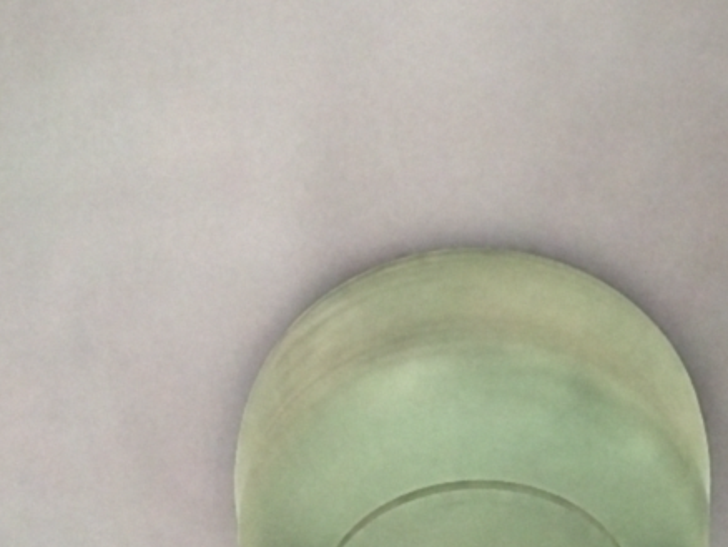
### Please determine how far apart the beige bowl at x=521, y=519 and the surface at x=546, y=123 are.
about 8.4 centimetres

### Find the distance between the beige bowl at x=521, y=519 and the camera.
about 10.3 centimetres

### Say the depth of the surface at x=546, y=123.
about 14.6 centimetres

### How much farther from the camera is the surface at x=198, y=125 than the surface at x=472, y=369?
about 4.5 centimetres

### Work out how far the surface at x=673, y=110 is from the camera's viewpoint.
about 14.1 centimetres

### Next, the distance between the surface at x=2, y=183 and the surface at x=472, y=369.
about 13.0 centimetres

### Estimate how far the surface at x=175, y=163 lies from the surface at x=673, y=110 in the physical scene.
about 11.2 centimetres

